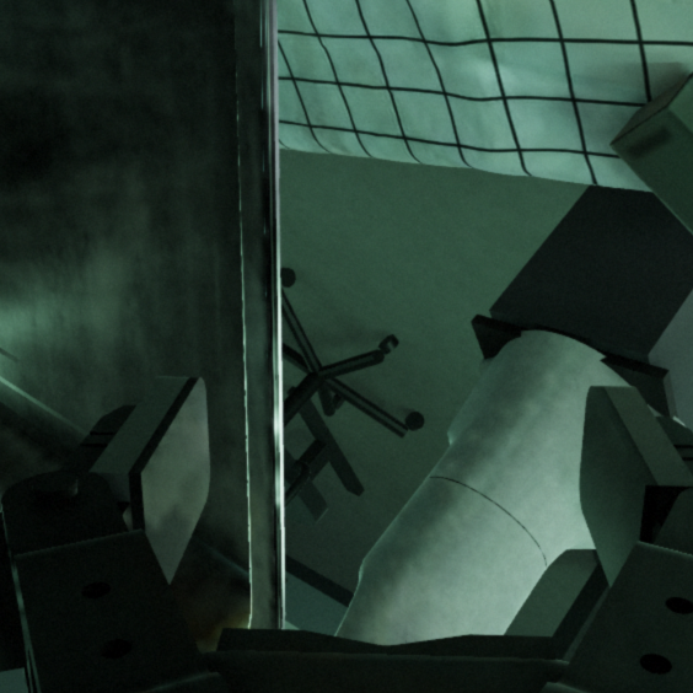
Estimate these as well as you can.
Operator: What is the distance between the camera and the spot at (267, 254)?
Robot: I'd estimate 169 mm.
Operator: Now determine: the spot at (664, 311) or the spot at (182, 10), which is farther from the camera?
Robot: It's the spot at (664, 311).
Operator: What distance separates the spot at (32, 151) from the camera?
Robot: 272 mm from the camera.
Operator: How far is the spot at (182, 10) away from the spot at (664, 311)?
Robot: Best guess: 560 mm.
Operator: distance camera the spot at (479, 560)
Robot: 636 mm from the camera.
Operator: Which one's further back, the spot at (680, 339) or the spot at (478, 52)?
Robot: The spot at (680, 339), by depth.
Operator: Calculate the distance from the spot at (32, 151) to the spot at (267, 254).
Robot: I'd say 133 mm.
